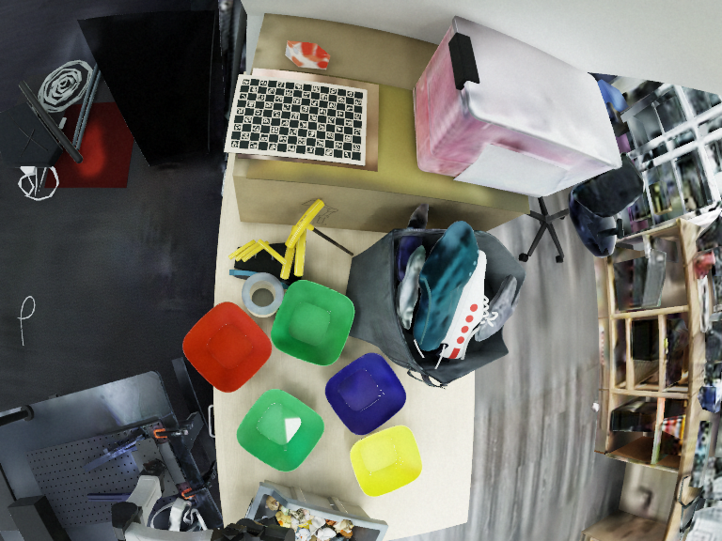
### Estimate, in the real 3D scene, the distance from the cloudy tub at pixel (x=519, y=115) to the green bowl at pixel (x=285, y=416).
92.1 centimetres

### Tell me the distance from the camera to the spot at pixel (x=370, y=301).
90.6 centimetres

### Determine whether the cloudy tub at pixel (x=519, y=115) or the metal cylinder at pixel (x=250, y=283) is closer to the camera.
The cloudy tub

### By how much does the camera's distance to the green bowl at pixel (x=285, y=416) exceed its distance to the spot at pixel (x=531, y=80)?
33.4 centimetres

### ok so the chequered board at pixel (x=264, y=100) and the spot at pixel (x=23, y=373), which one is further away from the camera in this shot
The spot at pixel (x=23, y=373)

